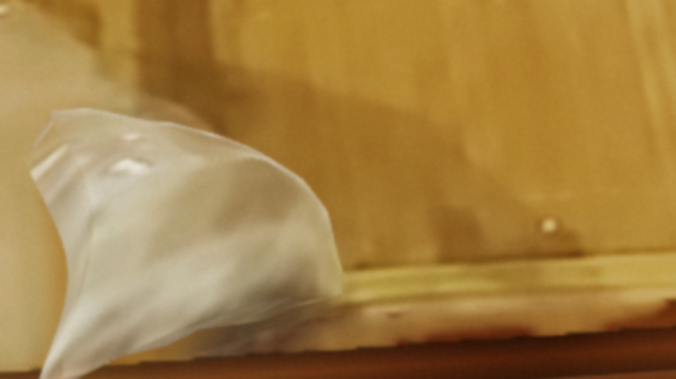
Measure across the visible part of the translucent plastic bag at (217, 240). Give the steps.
Real span ~ 6.8 cm
Endpoints: (64, 248), (333, 234)
Span in pixels = sqrt((333 - 64)**2 + (248 - 234)**2) = 269 px
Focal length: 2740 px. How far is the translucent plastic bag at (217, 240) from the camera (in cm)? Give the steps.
Depth = focal length * real span / span in pixels = 2740 * 6.8 / 269 = 69.3 cm
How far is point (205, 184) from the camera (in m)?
0.688
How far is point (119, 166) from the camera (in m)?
0.698
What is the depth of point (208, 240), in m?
0.682
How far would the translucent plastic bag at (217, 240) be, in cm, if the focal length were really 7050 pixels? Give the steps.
Depth = focal length * real span / span in pixels = 7050 * 6.8 / 269 = 178.2 cm
